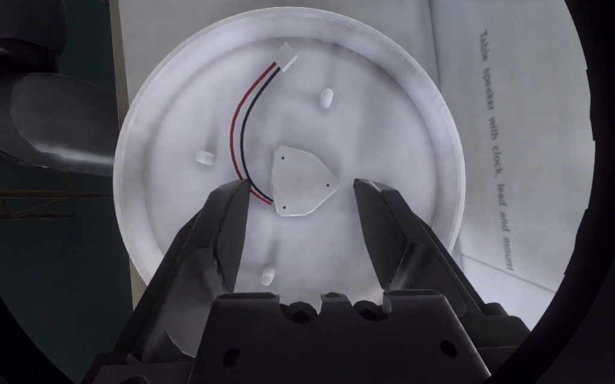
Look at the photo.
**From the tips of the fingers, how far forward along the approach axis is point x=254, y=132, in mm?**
Point x=254, y=132: 22 mm.

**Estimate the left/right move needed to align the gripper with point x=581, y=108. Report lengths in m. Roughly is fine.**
It's 0.13 m right.

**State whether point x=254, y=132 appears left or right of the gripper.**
I'd say left.

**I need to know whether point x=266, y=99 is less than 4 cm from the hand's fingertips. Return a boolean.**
false

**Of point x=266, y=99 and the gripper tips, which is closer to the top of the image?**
Point x=266, y=99 is nearer the top of the image than the gripper tips.

